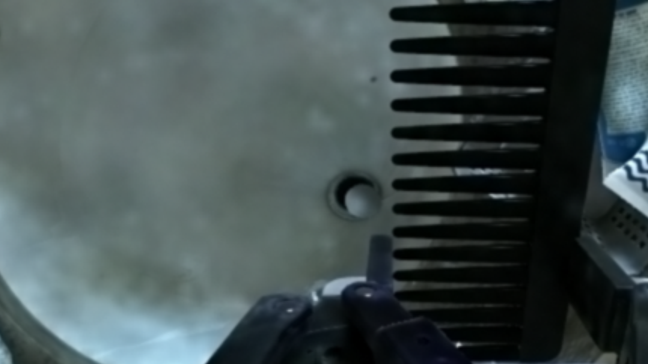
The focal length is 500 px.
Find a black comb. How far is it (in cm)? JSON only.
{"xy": [538, 273], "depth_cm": 16.6}
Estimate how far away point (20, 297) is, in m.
0.421
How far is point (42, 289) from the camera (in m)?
0.437
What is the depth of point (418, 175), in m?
0.492
